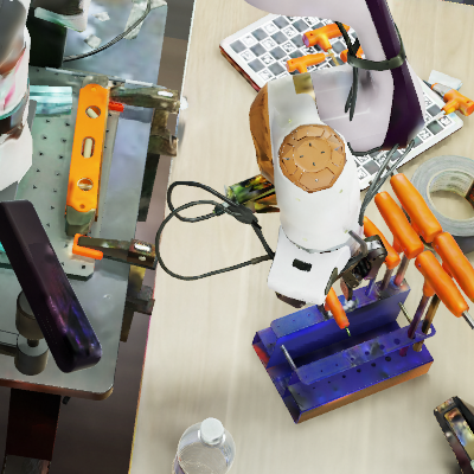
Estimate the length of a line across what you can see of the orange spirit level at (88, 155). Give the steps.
Actual size ≈ 3.8 cm
Edge pixels: (72, 154), (102, 157)
Apparent size = sqrt((102 - 72)^2 + (157 - 154)^2) = 30 px
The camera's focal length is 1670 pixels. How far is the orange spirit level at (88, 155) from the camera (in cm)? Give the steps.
Distance from the camera = focal length * actual size / apparent size = 1670 * 3.8 / 30 = 211.5 cm
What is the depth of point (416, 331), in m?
2.044
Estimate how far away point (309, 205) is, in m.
1.676
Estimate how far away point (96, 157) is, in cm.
206.0
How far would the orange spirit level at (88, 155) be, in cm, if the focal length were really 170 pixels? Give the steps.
Distance from the camera = focal length * actual size / apparent size = 170 * 3.8 / 30 = 21.5 cm
